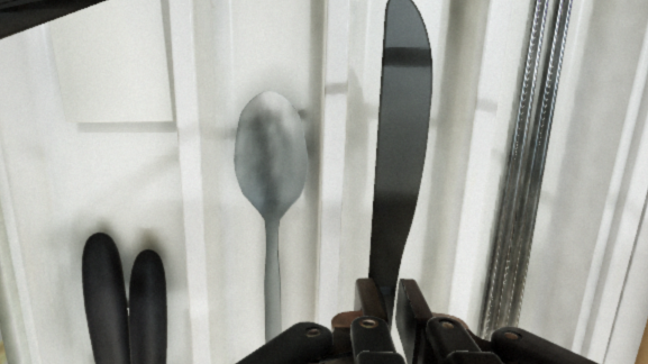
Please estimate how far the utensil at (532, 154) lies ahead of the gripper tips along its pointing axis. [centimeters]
5.2 cm.
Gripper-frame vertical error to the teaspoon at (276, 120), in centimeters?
7.4 cm up.
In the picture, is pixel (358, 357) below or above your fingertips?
Below.
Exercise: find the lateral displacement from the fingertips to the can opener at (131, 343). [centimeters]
13.2 cm to the left.
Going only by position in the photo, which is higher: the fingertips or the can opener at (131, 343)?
The fingertips.
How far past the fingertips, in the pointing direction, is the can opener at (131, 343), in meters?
0.041 m.
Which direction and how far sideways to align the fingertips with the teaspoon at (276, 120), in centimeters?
4.8 cm to the left.
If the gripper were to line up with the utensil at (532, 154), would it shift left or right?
Right.
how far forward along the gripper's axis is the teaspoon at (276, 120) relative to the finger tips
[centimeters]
5.3 cm.
